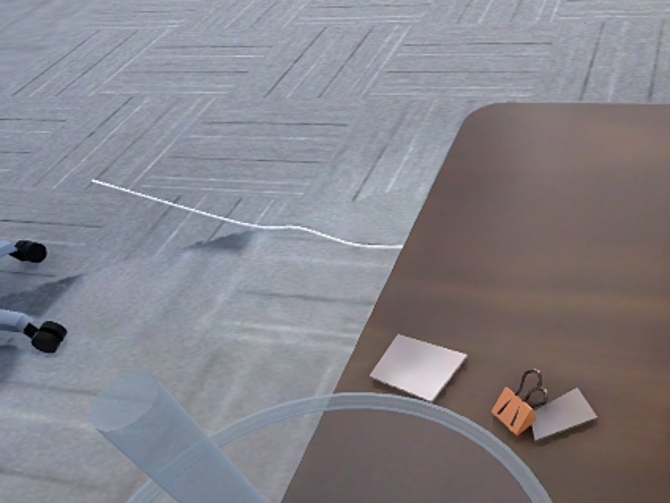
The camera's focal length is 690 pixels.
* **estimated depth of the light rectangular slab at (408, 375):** 337 mm
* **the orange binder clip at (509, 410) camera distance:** 299 mm
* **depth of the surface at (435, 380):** 330 mm
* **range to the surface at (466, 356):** 337 mm
